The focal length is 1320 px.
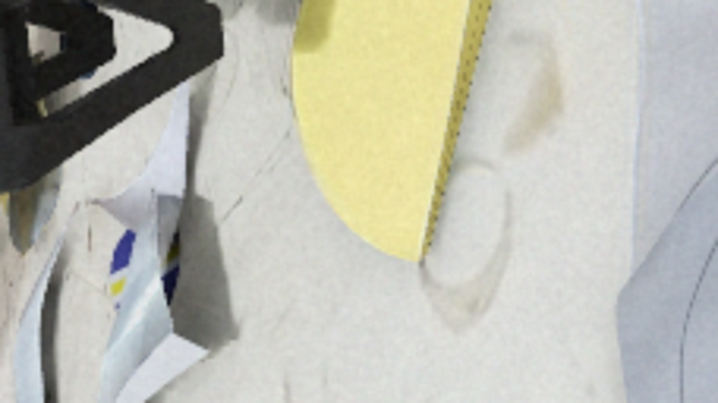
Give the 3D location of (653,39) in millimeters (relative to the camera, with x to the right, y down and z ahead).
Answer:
(68, -37, 317)

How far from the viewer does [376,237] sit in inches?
15.00

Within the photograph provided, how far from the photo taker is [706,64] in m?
0.30

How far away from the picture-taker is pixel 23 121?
32.2 cm

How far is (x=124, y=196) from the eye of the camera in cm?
54.6

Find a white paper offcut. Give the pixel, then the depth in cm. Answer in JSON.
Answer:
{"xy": [127, 360], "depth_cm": 47.1}

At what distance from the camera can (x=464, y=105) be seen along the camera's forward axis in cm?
37.2

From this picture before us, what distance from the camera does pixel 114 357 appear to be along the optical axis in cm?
48.1

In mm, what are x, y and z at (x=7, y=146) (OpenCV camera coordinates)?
(-86, -14, 317)

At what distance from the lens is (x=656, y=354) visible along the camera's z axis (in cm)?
27.8

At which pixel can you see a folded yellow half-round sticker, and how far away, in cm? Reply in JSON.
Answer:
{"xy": [382, 83], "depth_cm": 38.6}

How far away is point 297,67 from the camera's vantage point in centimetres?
41.0
